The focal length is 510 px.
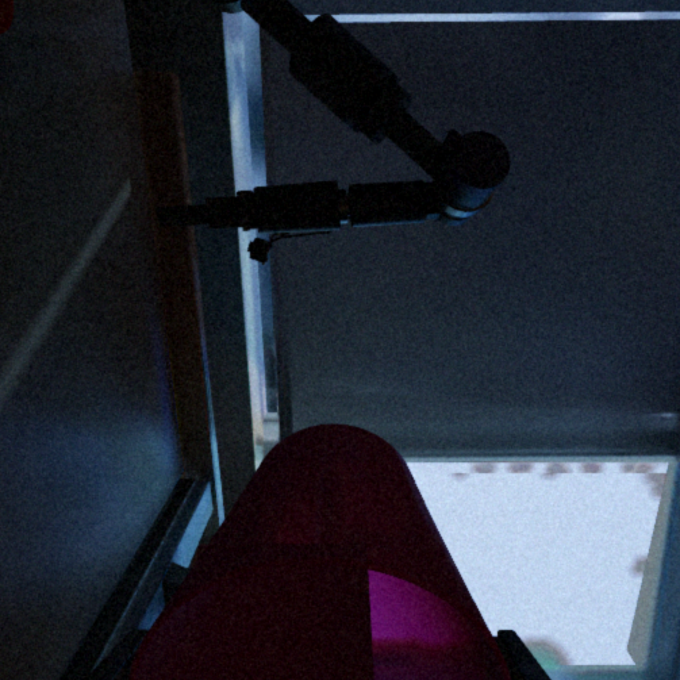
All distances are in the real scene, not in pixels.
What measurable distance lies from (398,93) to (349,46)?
0.068m

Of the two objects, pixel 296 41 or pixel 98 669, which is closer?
pixel 98 669

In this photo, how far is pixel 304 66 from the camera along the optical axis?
55.0 cm

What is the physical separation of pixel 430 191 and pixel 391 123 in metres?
0.085

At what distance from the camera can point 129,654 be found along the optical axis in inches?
4.45

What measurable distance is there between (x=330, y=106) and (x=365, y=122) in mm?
45

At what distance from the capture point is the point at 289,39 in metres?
0.564

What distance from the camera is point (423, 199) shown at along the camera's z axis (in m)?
0.570

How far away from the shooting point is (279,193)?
0.502 m

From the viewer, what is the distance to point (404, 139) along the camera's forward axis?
0.553m

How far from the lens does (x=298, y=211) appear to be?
50.5 centimetres

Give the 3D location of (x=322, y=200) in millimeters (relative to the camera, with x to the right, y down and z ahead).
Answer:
(-17, -135, 504)

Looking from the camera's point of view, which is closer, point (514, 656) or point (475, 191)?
point (514, 656)

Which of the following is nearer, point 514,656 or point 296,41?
point 514,656

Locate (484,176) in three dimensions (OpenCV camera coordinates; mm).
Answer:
(141, -159, 502)

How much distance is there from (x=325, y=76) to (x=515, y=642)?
551mm

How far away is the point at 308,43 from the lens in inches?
21.21
